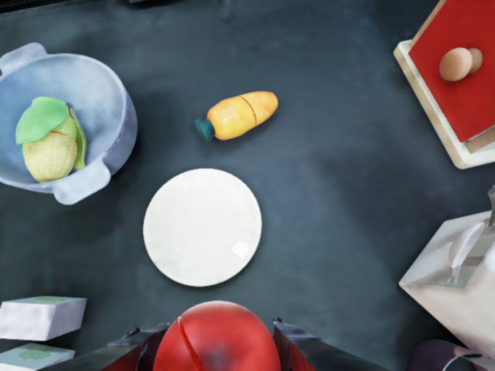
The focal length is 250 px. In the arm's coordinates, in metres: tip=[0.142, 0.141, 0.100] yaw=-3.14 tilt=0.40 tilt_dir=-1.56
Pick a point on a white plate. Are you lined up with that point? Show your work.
White plate: pixel (203, 241)
Spot straight below the gripper: (224, 332)
Gap right in the image ≈ -0.026 m
Gap up in the image ≈ 0.053 m
Image right, in the arm's axes = (cos(yaw), sin(yaw)) = (cos(-3.14), sin(-3.14)) = (-1.000, -0.002)
Image up, in the arm's axes = (-sin(yaw), cos(yaw)) = (0.002, -1.000)
Move = gap right × image right + gap up × image up = -0.026 × (-1.000, -0.002) + 0.053 × (0.002, -1.000) = (0.026, -0.053) m
New position = tip + move = (0.142, 0.141) + (0.026, -0.053) = (0.168, 0.088) m
Length of the move = √(0.026² + (-0.053)²) = 0.059 m
Lined up (within 0.02 m)? 0.059 ≥ 0.02, so no
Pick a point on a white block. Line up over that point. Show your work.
White block: pixel (32, 326)
Spot straight below the gripper: (224, 332)
Gap right in the image ≈ -0.128 m
Gap up in the image ≈ -0.005 m (as if seen from straight overhead; perspective puts the point's pixel above the landing spot)
Image right, in the arm's axes = (cos(yaw), sin(yaw)) = (cos(-3.14), sin(-3.14)) = (-1.000, -0.002)
Image up, in the arm's axes = (-sin(yaw), cos(yaw)) = (0.002, -1.000)
Move = gap right × image right + gap up × image up = -0.128 × (-1.000, -0.002) + (-0.005) × (0.002, -1.000) = (0.128, 0.005) m
New position = tip + move = (0.142, 0.141) + (0.128, 0.005) = (0.270, 0.146) m
Length of the move = √(0.128² + 0.005²) = 0.128 m
Already lined up (within 0.02 m)? 0.128 ≥ 0.02, so no
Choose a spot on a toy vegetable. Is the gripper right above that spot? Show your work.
Toy vegetable: pixel (41, 110)
Spot straight below the gripper: (224, 332)
Gap right in the image ≈ -0.157 m
Gap up in the image ≈ 0.154 m
Image right, in the arm's axes = (cos(yaw), sin(yaw)) = (cos(-3.14), sin(-3.14)) = (-1.000, -0.002)
Image up, in the arm's axes = (-sin(yaw), cos(yaw)) = (0.002, -1.000)
Move = gap right × image right + gap up × image up = -0.157 × (-1.000, -0.002) + 0.154 × (0.002, -1.000) = (0.157, -0.154) m
New position = tip + move = (0.142, 0.141) + (0.157, -0.154) = (0.299, -0.013) m
Length of the move = √(0.157² + (-0.154)²) = 0.220 m
Lined up (within 0.02 m)? 0.220 ≥ 0.02, so no
